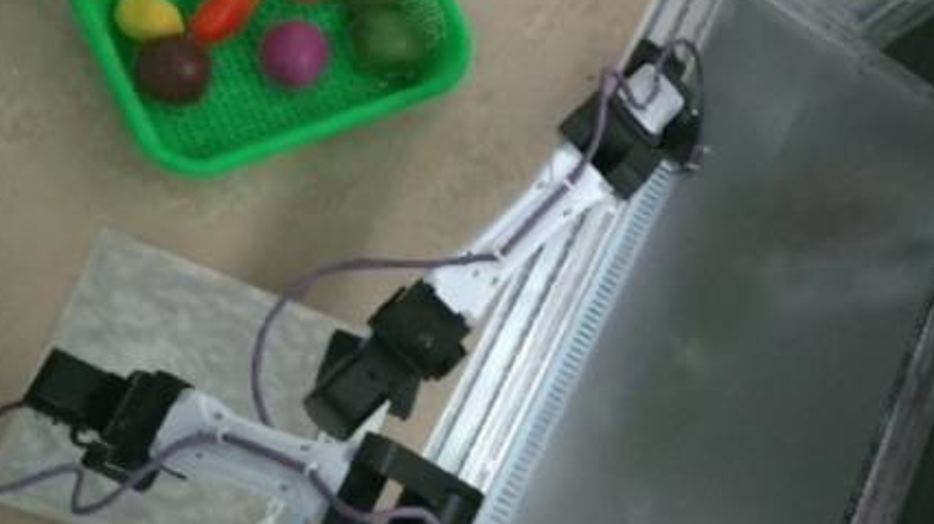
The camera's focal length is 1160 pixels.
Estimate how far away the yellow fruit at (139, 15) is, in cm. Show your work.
True span ~ 6.2 cm
Edge pixels: (116, 21), (175, 7)
Span in the image = sqrt((175 - 116)**2 + (21 - 7)**2) = 61 px
Depth = focal length * true span / span in the image = 1160 * 6.2 / 61 = 117.9 cm
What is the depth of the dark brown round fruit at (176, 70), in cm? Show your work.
True span ~ 7.9 cm
Edge pixels: (132, 70), (212, 70)
Span in the image = 212 - 132 = 80 px
Depth = focal length * true span / span in the image = 1160 * 7.9 / 80 = 114.5 cm
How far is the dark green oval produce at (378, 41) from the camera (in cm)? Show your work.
True span ~ 8.7 cm
Edge pixels: (348, 41), (426, 41)
Span in the image = 426 - 348 = 78 px
Depth = focal length * true span / span in the image = 1160 * 8.7 / 78 = 129.4 cm
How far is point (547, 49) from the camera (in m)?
1.436
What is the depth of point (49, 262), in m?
1.197
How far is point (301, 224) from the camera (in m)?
1.294
